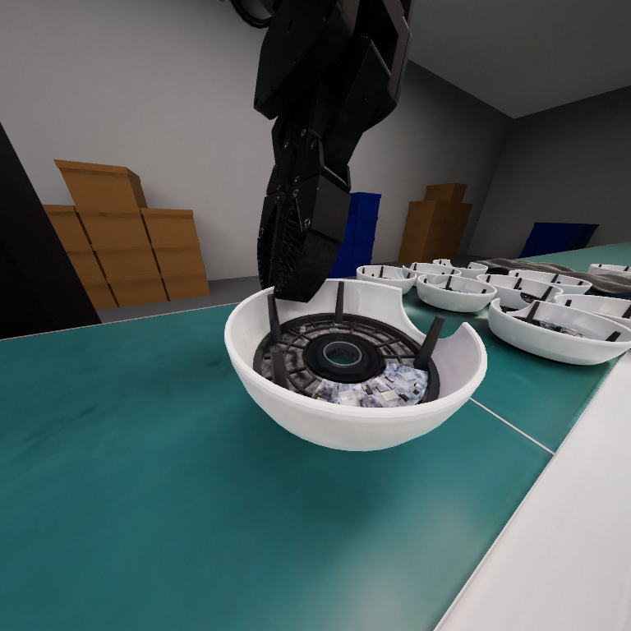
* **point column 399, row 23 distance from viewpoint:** 104 millimetres
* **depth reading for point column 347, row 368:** 107 millimetres
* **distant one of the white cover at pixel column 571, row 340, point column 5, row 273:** point column 5, row 273
